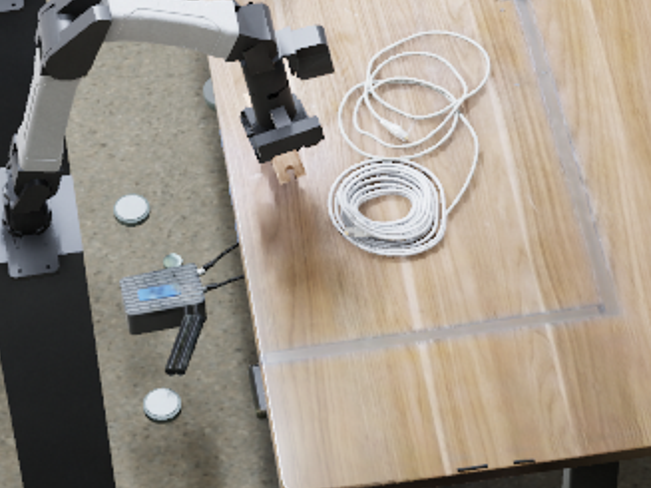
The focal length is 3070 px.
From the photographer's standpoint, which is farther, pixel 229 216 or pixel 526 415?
pixel 229 216

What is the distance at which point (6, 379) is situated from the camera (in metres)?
4.475

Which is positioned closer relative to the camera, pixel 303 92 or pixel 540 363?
pixel 540 363

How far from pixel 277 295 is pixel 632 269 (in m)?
0.488

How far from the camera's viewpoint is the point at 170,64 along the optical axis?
5.639 m

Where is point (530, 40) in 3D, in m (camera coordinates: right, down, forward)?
(0.300, -0.297, 4.489)

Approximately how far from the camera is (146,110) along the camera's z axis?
219.39 inches

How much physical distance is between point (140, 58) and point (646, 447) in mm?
1878

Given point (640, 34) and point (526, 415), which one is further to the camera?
point (640, 34)

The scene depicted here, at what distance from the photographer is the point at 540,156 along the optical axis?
4353 millimetres

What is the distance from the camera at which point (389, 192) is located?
4310 millimetres

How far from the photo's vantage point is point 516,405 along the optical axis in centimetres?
409.0

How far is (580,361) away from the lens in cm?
413.2

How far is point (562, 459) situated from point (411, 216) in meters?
0.445

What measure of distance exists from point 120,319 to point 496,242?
118.7 centimetres

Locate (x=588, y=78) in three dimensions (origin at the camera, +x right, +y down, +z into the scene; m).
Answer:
(0.380, -0.239, 4.441)

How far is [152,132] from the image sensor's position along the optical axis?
554.0cm
